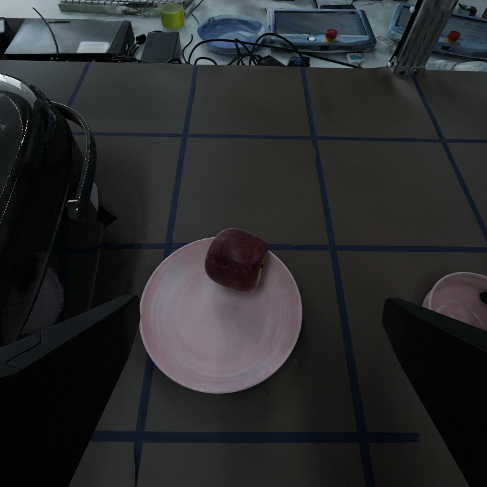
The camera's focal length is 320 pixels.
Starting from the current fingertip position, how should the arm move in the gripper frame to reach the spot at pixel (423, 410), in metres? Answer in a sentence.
That's 0.198 m to the right, 0.230 m down and 0.182 m forward.
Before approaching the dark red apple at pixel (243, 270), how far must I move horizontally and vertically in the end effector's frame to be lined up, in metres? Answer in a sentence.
The in-plane displacement from the gripper axis to the dark red apple at pixel (243, 270) amounts to 0.005 m to the left and 0.082 m down.
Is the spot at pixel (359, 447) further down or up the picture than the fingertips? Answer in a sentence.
The spot at pixel (359, 447) is further down in the picture.
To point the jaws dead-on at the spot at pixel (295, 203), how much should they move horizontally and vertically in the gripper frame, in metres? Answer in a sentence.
Aligning the claw with the spot at pixel (295, 203) in the tool frame takes 0.080 m to the right and 0.036 m down.
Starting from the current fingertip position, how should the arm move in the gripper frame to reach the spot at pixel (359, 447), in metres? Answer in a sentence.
That's 0.118 m to the right, 0.252 m down and 0.155 m forward.
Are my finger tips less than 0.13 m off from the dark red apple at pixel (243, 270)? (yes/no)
No
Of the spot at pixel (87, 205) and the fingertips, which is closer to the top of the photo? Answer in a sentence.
The spot at pixel (87, 205) is closer to the top edge than the fingertips.
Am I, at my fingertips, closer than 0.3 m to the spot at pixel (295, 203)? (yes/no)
No
